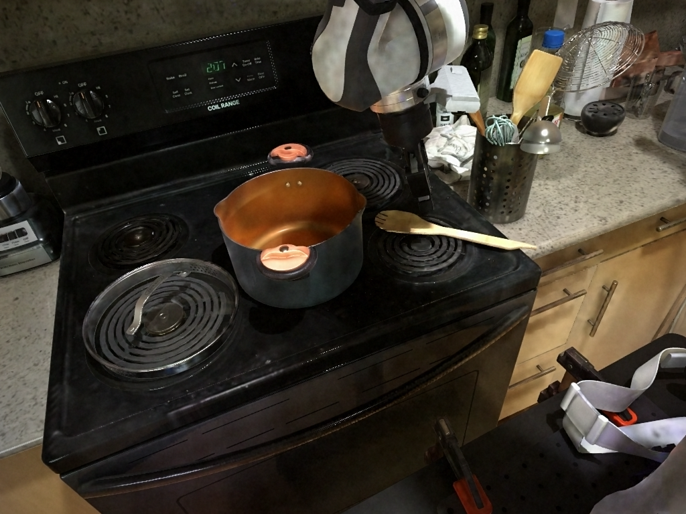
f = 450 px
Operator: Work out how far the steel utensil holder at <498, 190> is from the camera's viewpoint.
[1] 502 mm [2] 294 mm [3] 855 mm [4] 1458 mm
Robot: 3
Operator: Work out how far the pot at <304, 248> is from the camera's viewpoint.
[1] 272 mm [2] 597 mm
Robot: 2
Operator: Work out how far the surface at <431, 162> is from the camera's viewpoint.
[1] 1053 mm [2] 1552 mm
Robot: 1
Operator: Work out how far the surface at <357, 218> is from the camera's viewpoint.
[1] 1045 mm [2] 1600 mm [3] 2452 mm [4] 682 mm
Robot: 4
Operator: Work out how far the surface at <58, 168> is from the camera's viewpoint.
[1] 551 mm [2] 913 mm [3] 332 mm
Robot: 2
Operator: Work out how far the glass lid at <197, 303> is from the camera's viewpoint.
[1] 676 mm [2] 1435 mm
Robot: 1
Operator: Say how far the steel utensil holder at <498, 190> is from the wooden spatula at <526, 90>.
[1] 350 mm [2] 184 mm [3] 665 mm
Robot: 2
